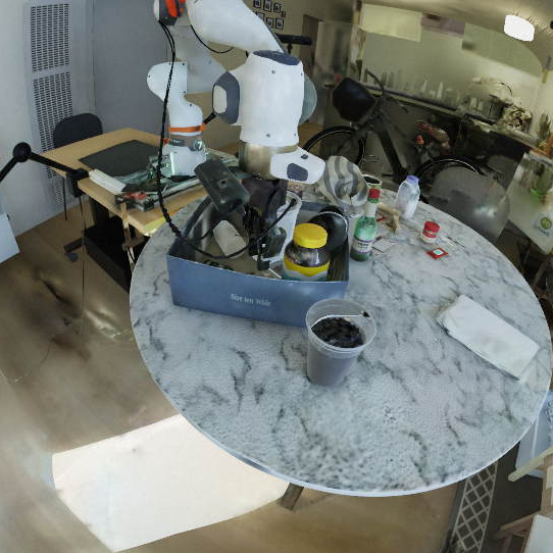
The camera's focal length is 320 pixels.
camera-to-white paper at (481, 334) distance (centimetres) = 56.0
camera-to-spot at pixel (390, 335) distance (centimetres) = 56.5
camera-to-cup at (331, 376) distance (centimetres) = 44.6
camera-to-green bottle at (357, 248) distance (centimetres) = 71.8
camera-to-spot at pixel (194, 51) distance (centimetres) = 72.8
